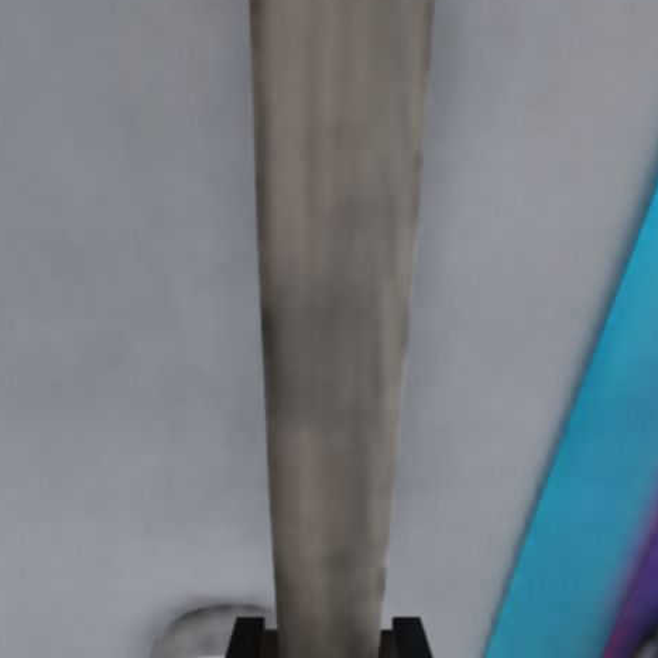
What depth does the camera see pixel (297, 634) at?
About 8.1 cm.
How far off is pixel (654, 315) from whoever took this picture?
About 11.0 cm.
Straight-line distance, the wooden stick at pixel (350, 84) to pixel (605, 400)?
About 9.6 cm.
